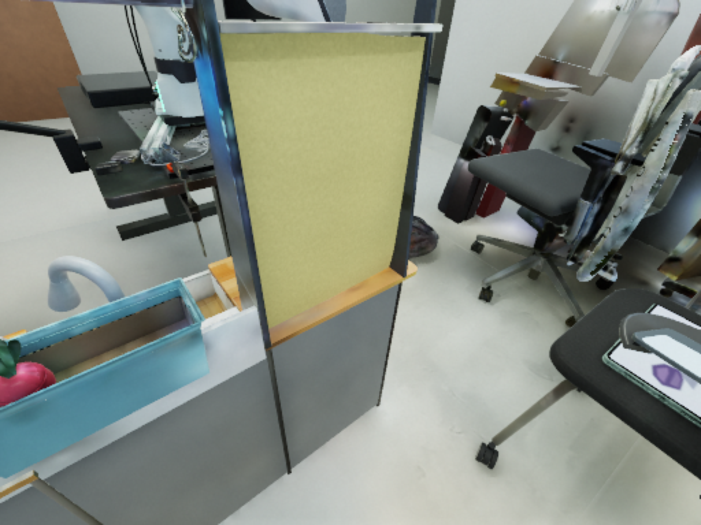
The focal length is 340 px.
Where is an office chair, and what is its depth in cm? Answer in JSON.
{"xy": [646, 164], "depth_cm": 94.3}
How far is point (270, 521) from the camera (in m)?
0.861
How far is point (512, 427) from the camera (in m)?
0.902
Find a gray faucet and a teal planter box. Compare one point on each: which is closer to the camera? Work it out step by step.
Gray faucet: pixel (58, 295), depth ≈ 46.0 cm
Teal planter box: pixel (138, 356), depth ≈ 39.4 cm
Depths: 39.4 < 46.0
Closer to the camera: teal planter box
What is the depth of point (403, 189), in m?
0.658
